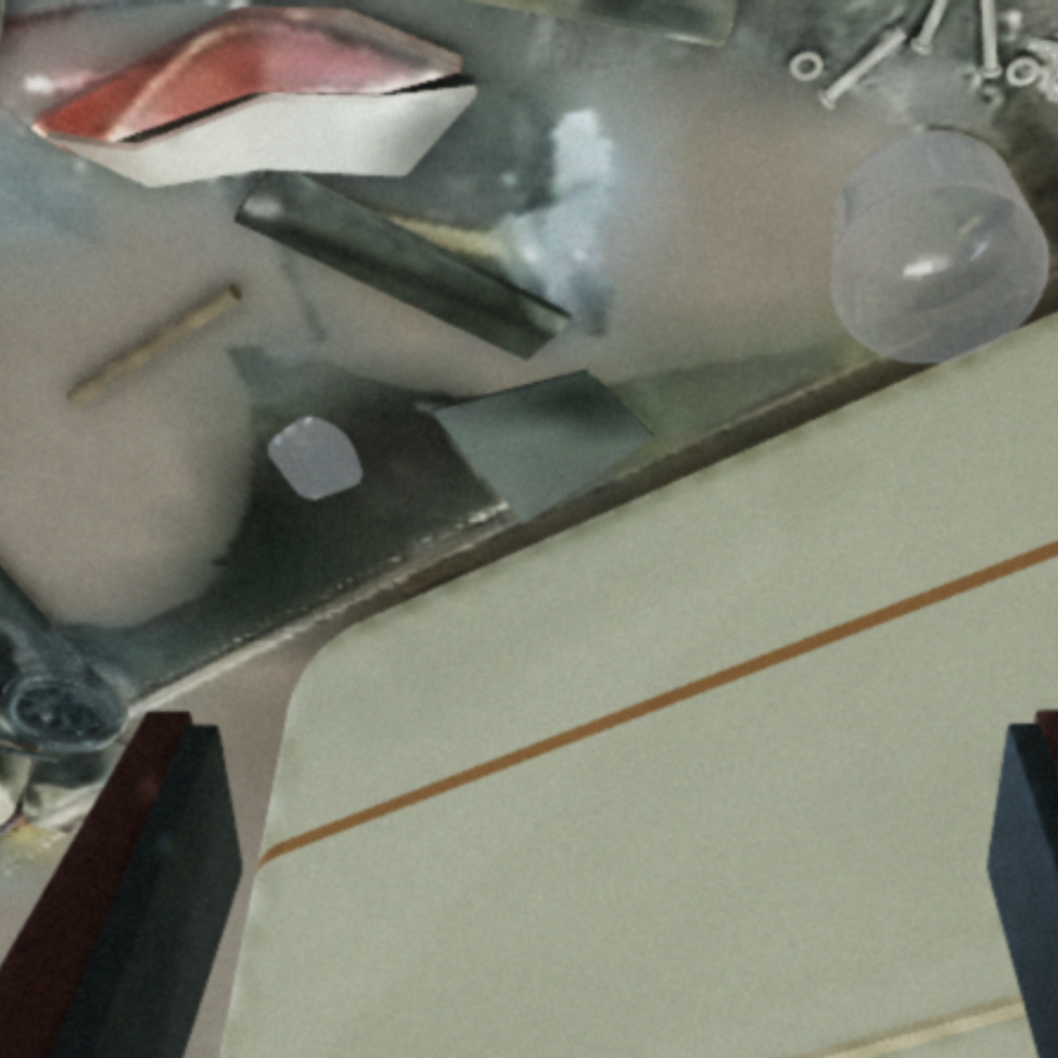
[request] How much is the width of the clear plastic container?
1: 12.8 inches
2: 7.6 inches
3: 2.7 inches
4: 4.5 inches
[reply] 3
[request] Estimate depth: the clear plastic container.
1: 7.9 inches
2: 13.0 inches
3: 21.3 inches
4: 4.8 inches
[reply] 3
